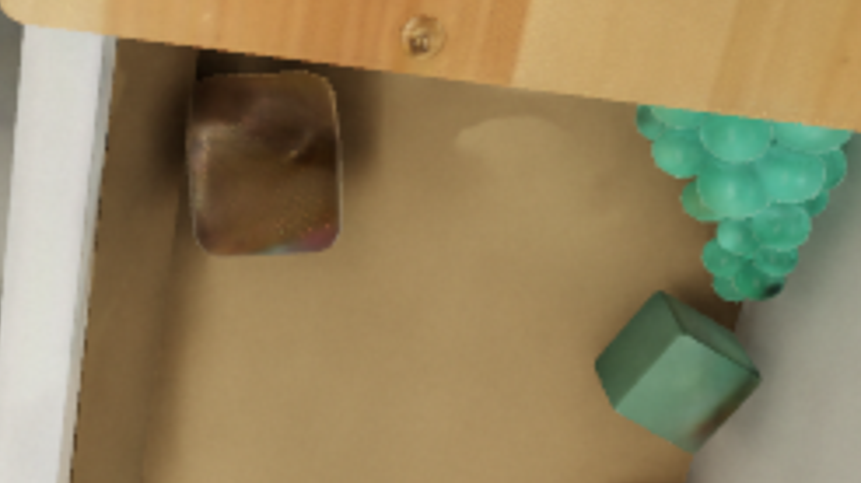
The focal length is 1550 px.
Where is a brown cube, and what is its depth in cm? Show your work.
Position in the image: (257, 134)
Opposite edges: (259, 74), (268, 255)
Span in the image = √((268 − 259)² + (255 − 74)²) = 181 px
True span ≈ 3.7 cm
Depth = focal length × true span / span in the image = 1550 × 3.7 / 181 = 31.7 cm
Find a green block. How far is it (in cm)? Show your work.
Position in the image: (680, 351)
Opposite edges: (623, 326), (727, 418)
Span in the image = √((727 − 623)² + (418 − 326)²) = 139 px
True span ≈ 3.0 cm
Depth = focal length × true span / span in the image = 1550 × 3.0 / 139 = 33.5 cm
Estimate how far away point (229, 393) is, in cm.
36.0
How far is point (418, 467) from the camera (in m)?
0.37
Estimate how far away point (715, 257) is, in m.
0.33
